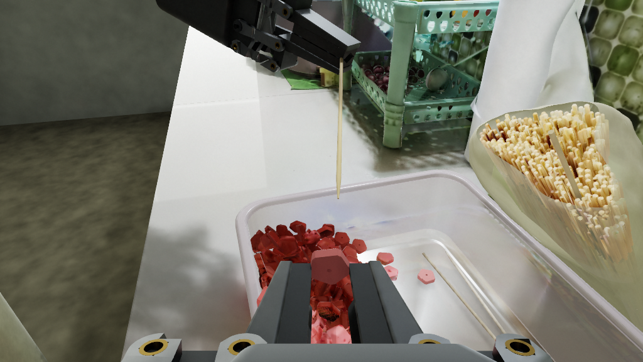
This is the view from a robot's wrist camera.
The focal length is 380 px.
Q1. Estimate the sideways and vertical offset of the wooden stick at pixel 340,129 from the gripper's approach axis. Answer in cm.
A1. Right: 0.8 cm / up: 5.7 cm

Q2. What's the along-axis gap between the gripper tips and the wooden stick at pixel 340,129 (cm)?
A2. ~9.0 cm

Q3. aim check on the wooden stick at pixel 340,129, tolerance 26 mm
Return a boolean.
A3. False

